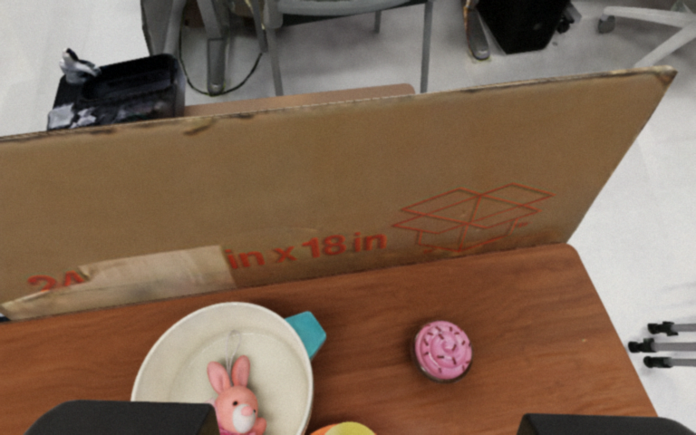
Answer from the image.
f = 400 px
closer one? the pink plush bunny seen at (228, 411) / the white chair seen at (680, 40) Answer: The pink plush bunny.
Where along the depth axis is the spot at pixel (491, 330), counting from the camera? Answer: Roughly 14 in.
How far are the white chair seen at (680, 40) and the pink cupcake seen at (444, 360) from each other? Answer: Roughly 72 in.
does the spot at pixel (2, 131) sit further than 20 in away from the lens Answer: Yes.
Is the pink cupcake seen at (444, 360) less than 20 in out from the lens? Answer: Yes.
